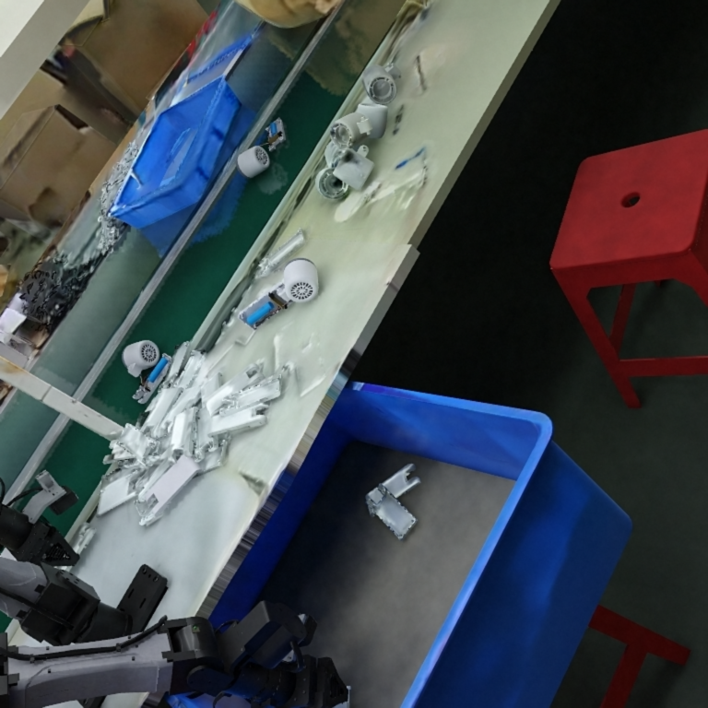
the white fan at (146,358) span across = 7 cm
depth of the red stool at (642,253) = 135 cm
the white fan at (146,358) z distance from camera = 161 cm
